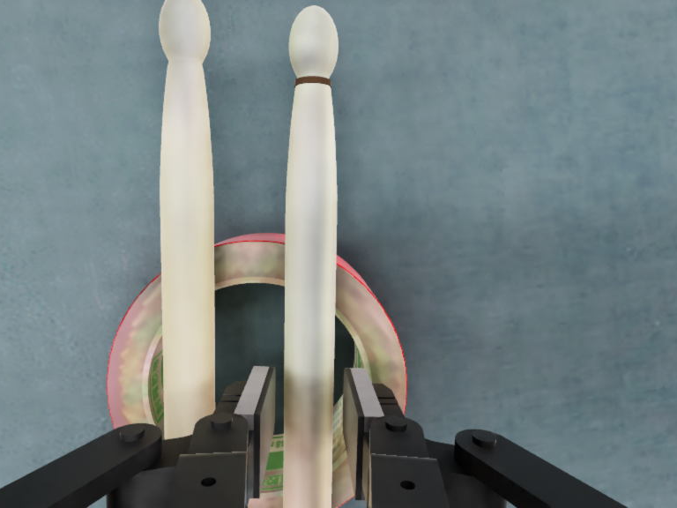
Camera distance of pixel 272,40?

0.188 metres

Is pixel 608,313 nearer than 0.17 metres to the camera or not?

No

The wooden drumstick at pixel 182,336 is how far from the camera?

0.140 metres

